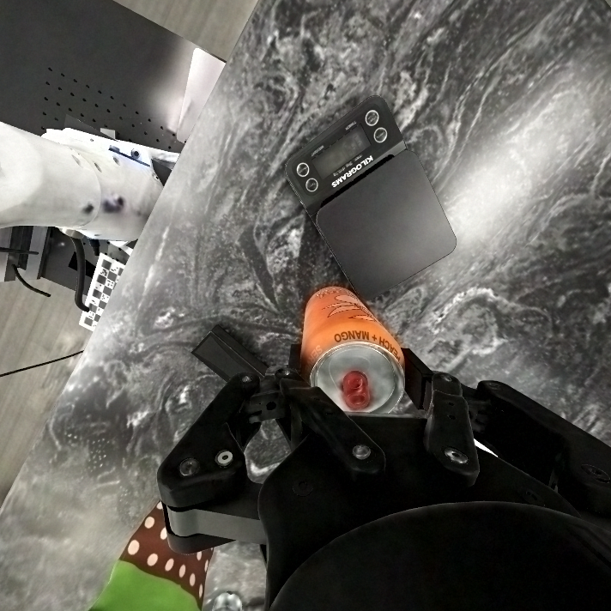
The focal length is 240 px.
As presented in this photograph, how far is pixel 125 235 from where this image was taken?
433mm

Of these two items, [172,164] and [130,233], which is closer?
[130,233]

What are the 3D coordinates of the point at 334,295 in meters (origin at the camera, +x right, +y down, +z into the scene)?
(0.027, -0.009, 0.222)

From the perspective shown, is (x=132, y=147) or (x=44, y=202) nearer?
(x=44, y=202)

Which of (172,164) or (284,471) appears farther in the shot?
(172,164)

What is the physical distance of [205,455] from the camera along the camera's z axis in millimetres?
70

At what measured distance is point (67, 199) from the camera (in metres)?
0.29

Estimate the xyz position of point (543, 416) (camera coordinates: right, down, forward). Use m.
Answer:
(0.090, 0.042, 0.091)

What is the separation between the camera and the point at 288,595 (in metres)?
0.04

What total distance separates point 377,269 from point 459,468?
9.95 inches

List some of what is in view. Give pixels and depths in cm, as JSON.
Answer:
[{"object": "black kitchen scale", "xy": [397, 221], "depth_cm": 28.2}]

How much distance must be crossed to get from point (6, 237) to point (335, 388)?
806 millimetres

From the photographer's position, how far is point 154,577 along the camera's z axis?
300 millimetres

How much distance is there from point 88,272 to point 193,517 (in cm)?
71.3

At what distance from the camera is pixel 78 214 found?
0.31 metres

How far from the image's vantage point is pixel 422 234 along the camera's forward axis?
285mm

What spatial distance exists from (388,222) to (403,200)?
0.091 ft

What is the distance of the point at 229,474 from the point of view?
0.213ft
